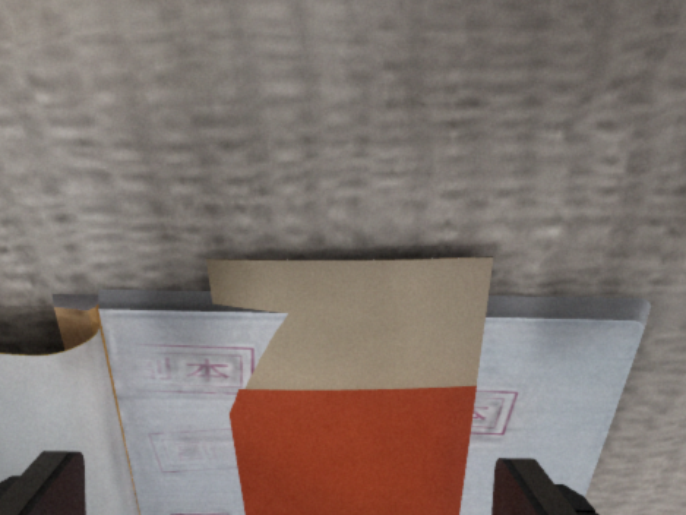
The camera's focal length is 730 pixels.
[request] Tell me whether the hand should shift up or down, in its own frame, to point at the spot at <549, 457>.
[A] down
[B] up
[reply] A
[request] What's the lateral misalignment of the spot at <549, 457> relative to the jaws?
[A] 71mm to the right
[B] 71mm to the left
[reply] A
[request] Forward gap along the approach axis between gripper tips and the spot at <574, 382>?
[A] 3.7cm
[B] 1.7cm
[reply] A
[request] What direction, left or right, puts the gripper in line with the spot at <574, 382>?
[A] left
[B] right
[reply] B
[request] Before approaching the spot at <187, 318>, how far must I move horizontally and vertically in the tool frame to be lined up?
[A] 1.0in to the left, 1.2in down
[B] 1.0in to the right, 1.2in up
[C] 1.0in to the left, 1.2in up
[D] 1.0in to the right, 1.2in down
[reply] C
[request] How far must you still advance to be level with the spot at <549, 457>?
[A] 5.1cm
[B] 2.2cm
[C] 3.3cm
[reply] A
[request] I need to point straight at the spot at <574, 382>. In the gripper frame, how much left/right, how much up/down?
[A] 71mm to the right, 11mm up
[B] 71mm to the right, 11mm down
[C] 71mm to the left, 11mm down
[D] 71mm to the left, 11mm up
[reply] A
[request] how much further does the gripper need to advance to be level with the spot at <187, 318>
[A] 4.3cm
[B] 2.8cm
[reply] B
